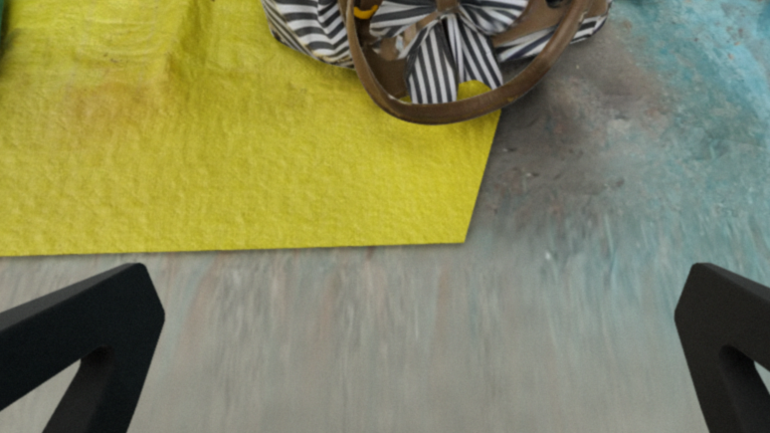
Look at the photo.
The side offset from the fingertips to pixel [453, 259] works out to 2.3 cm right.
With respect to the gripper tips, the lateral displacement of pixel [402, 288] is 2.5 cm left.
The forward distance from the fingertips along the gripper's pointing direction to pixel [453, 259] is 30.5 cm.
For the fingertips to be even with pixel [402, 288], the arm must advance 27.6 cm.
